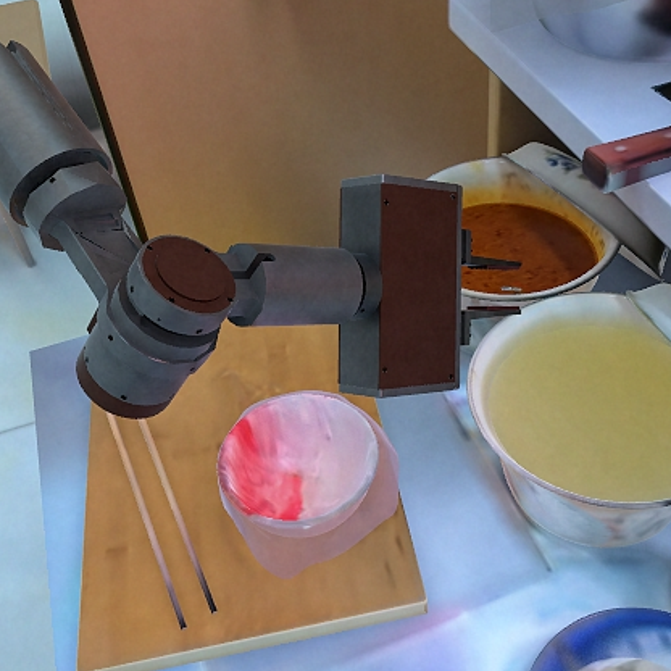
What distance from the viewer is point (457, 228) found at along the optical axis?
622 mm

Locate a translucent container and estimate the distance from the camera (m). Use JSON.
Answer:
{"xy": [271, 489], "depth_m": 0.746}

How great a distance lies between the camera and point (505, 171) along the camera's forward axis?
36.09 inches

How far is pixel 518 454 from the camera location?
0.677m

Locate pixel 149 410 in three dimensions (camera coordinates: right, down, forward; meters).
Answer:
(-0.116, 0.047, 0.536)

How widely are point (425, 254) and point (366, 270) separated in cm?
5.6

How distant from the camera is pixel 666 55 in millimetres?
696

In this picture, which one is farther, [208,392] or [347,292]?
[208,392]

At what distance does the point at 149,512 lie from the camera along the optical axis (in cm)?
76.6

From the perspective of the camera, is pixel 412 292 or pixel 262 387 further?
pixel 262 387

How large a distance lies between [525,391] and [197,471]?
0.306 m

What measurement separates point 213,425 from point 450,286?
0.315m

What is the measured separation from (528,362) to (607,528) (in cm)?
15.4

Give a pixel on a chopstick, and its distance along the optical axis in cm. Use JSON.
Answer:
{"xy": [141, 505], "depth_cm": 76.5}

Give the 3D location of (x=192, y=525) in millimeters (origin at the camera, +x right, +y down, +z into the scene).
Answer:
(-124, 165, 752)

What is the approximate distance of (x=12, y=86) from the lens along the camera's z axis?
537 millimetres

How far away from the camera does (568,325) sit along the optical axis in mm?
766

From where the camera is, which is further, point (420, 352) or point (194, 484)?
point (194, 484)

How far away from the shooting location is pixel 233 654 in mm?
687
